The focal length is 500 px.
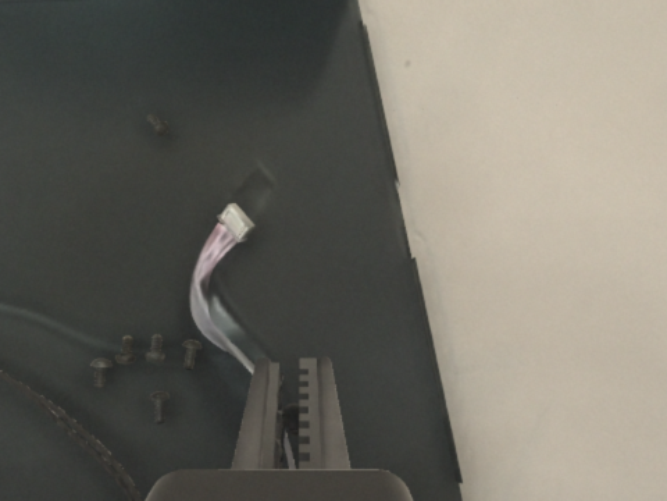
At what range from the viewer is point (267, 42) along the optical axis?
21.4 centimetres

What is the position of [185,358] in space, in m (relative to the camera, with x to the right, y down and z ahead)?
(-0.049, 0.036, 0.164)

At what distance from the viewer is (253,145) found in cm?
19.8

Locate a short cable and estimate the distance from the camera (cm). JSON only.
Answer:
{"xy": [199, 285], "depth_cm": 17.3}

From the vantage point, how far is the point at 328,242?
18.9 centimetres

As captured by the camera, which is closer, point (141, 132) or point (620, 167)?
point (141, 132)

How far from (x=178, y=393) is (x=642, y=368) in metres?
0.168

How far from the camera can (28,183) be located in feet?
0.588

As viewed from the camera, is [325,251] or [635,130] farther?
[635,130]

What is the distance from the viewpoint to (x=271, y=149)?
0.198 meters

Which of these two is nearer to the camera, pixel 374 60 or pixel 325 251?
pixel 325 251

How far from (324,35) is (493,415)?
0.168 metres

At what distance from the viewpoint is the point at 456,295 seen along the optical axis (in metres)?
0.192

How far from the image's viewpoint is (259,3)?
22.0cm

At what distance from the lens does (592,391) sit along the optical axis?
188 millimetres

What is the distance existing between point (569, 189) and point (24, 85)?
0.734 ft

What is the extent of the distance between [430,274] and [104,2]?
17.8 centimetres

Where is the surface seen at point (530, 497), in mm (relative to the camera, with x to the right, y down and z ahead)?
(65, 82, 172)
